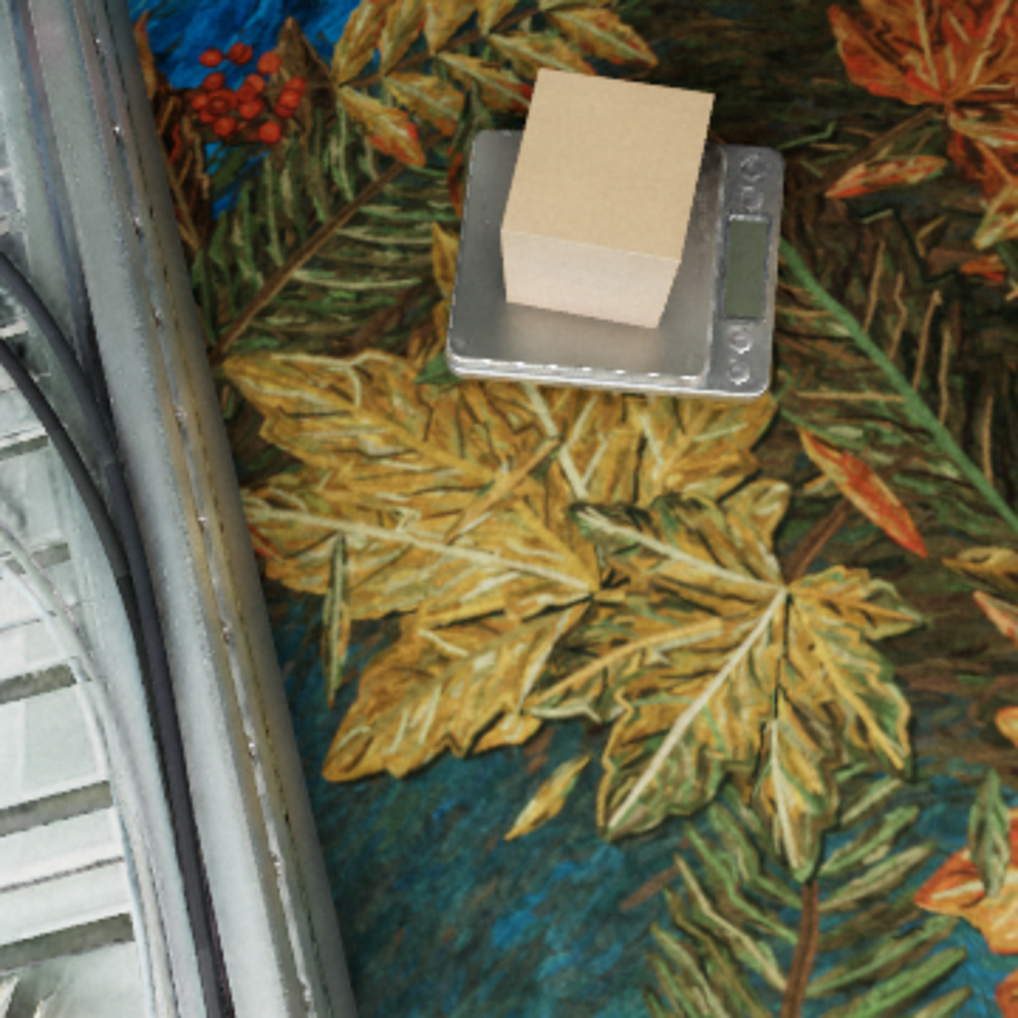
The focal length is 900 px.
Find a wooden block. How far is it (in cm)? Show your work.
Position in the image: (592, 221)
Edge pixels: (577, 313), (624, 79)
Apparent size = √((624 − 577)² + (313 − 79)²) = 239 px
Physical size ≈ 8.2 cm
Distance from the camera = focal length × physical size ÷ apparent size = 900 × 8.2 ÷ 239 = 30.9 cm
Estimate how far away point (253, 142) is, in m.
0.396
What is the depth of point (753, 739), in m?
0.336
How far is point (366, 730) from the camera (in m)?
0.347
